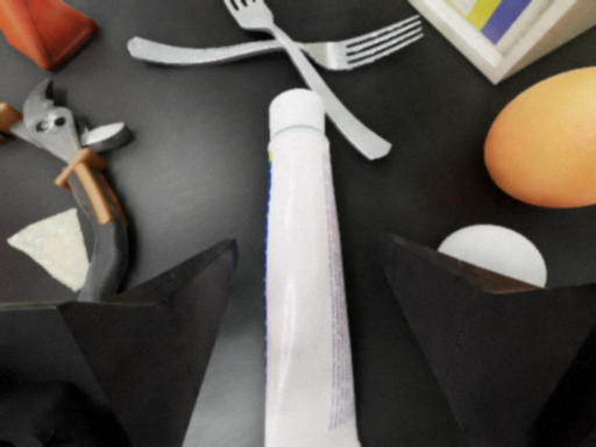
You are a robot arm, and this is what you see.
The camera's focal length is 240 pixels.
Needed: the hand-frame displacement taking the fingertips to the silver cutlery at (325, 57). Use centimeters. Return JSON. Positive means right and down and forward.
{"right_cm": 1.7, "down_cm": -9.1, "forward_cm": 10.1}
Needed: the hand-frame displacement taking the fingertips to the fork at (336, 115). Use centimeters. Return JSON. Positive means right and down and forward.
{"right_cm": 2.2, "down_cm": -5.4, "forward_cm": 7.1}
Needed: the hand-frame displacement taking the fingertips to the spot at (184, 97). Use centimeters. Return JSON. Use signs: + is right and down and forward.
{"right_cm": -7.8, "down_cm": -6.6, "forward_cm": 8.8}
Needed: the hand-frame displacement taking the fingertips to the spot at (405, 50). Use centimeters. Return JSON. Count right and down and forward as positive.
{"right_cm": 7.5, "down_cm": -9.7, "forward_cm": 10.8}
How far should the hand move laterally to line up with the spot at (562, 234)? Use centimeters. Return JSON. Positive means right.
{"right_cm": 14.5}
